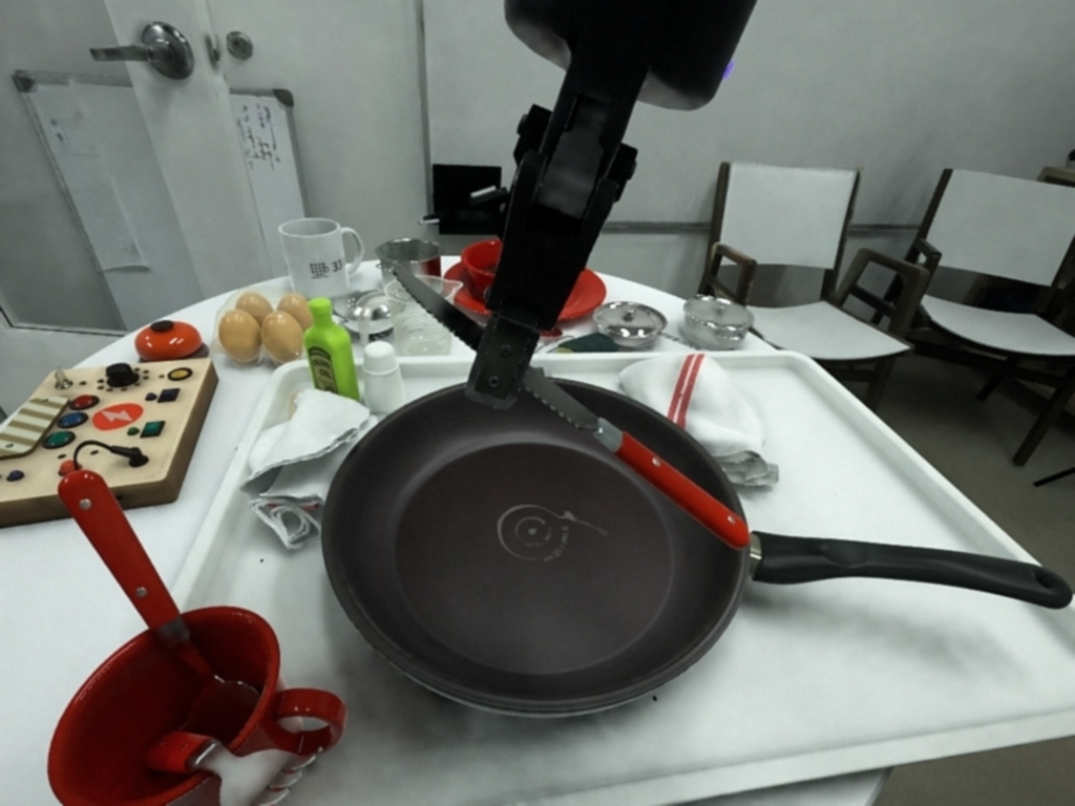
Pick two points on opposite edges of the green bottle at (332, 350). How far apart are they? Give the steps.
Real span ≈ 4.3 cm
Opposite edges: (306, 355), (351, 347)
Span in the image = sqrt((351 - 306)^2 + (355 - 347)^2) = 46 px
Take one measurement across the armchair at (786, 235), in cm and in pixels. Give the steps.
Real span ≈ 67.4 cm
Opposite edges: (716, 189), (912, 317)
Span in the image = sqrt((912 - 716)^2 + (317 - 189)^2) = 234 px
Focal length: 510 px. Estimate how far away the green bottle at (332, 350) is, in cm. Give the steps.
Distance from the camera = focal length * real span / span in the image = 510 * 4.3 / 46 = 47.7 cm
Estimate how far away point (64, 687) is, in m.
0.312
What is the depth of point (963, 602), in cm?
40.0
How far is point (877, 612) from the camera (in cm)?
38.8
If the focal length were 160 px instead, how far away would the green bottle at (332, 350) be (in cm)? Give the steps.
Distance from the camera = focal length * real span / span in the image = 160 * 4.3 / 46 = 15.0 cm
